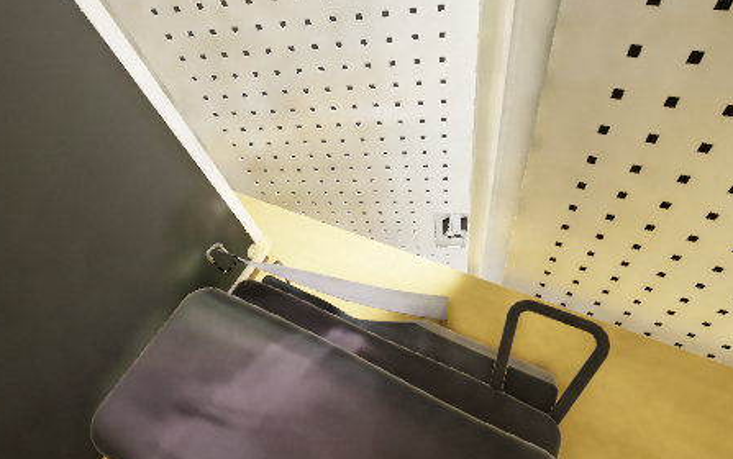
Determine whether the spot at <371, 453> or the spot at <71, 246> is closer to the camera. the spot at <371, 453>
Let me know the depth of the dark case at <299, 402>. 38.8 cm
Estimate how far from the lens the spot at <87, 227> is. 41.9 cm
Say which is nearer to the lens: the spot at <464, 174> or the spot at <251, 449>. the spot at <251, 449>
Report the point-to-point distance between the spot at <117, 118> and the dark case at <299, 402>. 34.0 cm
How far away from the viewer does the spot at <117, 118> sit? 41.0 cm
In this picture, how far from the camera is the spot at <396, 131>? 72.1 cm
